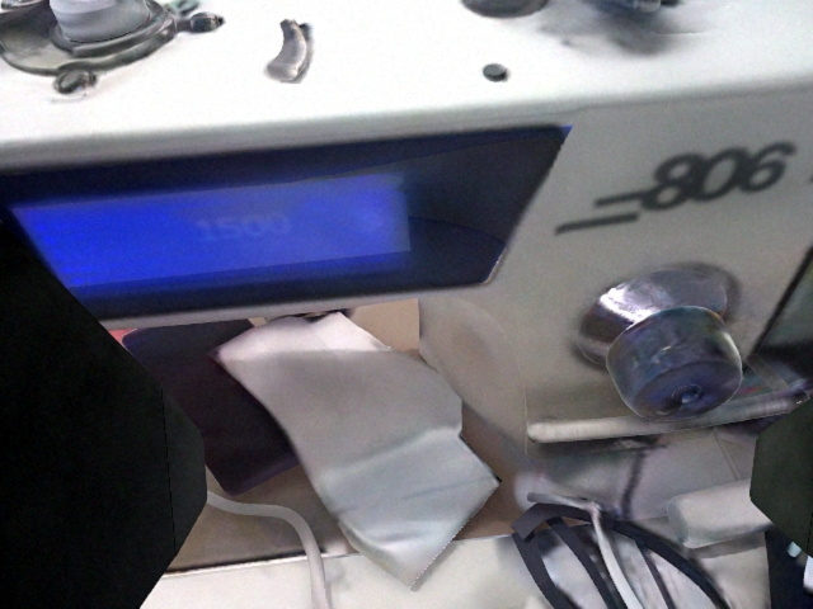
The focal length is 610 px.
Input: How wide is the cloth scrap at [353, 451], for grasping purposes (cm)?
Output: 9.5 centimetres
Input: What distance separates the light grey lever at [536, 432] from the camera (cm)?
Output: 25.4 centimetres
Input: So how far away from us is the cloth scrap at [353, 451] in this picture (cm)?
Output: 32.0 centimetres
